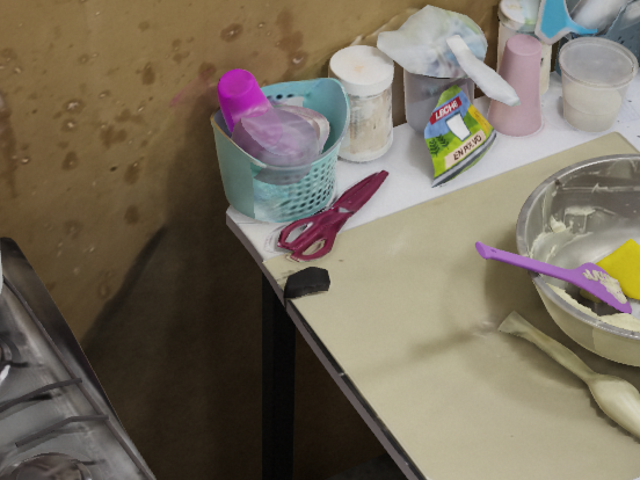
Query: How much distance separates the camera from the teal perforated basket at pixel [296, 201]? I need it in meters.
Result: Roughly 2.37 m.
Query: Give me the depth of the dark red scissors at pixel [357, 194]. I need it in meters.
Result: Roughly 2.43 m.
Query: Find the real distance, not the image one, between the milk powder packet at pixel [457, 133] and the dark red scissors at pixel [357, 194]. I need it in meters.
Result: Roughly 0.17 m.
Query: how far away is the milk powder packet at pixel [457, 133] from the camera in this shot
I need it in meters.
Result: Roughly 2.47 m.
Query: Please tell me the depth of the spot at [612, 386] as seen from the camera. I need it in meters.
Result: Roughly 2.14 m.
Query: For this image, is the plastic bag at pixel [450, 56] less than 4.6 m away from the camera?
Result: Yes.
